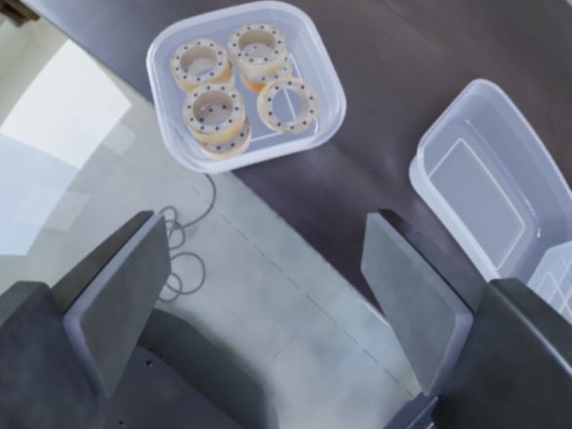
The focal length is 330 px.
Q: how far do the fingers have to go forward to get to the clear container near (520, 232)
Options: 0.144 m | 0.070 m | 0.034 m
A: 0.144 m
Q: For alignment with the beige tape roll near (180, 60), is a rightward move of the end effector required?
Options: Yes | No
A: No
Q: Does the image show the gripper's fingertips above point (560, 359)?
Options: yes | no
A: yes
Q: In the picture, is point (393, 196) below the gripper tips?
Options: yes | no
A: no
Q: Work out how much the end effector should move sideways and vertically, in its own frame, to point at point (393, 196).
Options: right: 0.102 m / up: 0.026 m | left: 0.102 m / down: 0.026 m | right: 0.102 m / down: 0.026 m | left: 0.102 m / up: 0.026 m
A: right: 0.102 m / down: 0.026 m
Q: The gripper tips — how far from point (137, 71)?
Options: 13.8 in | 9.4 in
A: 9.4 in
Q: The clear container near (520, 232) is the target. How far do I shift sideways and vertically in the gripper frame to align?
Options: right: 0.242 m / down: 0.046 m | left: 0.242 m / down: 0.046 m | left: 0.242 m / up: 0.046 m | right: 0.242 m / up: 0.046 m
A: right: 0.242 m / down: 0.046 m
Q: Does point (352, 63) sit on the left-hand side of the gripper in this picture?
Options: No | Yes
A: No
